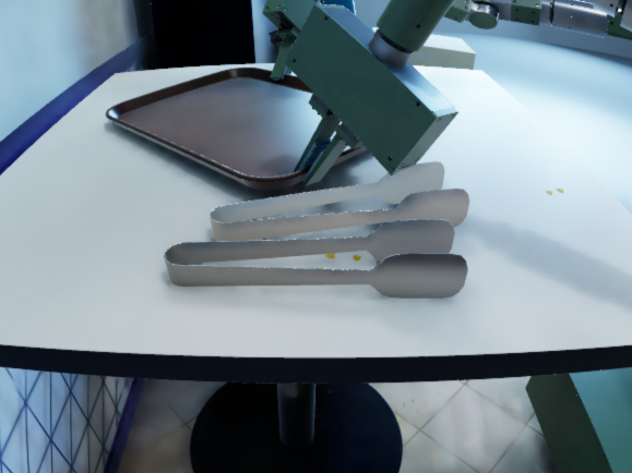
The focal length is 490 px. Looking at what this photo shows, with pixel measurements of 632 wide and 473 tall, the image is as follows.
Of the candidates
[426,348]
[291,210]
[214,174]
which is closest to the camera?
[426,348]

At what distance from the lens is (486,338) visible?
0.343 m

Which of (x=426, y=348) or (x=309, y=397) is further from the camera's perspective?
(x=309, y=397)

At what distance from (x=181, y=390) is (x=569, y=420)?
0.931 metres

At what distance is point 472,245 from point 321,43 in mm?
229

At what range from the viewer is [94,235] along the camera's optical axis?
448mm

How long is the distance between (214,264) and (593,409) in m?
0.852

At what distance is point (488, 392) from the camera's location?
46.96 inches

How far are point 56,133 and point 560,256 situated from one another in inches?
27.95

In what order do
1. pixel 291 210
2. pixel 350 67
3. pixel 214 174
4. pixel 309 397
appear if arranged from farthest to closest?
pixel 309 397, pixel 214 174, pixel 291 210, pixel 350 67

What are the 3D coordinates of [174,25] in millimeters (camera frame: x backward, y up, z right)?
(-1106, 525, -340)

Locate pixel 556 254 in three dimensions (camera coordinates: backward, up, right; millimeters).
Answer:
(-433, -15, 229)

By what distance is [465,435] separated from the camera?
1.085m

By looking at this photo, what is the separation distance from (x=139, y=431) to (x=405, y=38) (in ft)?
3.487

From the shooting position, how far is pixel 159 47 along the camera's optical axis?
1.135 metres

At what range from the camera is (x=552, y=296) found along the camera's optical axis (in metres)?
0.382

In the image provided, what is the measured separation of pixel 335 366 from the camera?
333mm

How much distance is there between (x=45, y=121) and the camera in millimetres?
737

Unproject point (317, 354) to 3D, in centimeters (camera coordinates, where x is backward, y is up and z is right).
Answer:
(-33.0, -8.0, 0.1)

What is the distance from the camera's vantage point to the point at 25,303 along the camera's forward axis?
36.3 cm

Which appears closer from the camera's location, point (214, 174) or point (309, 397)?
point (214, 174)

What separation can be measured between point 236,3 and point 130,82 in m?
0.356
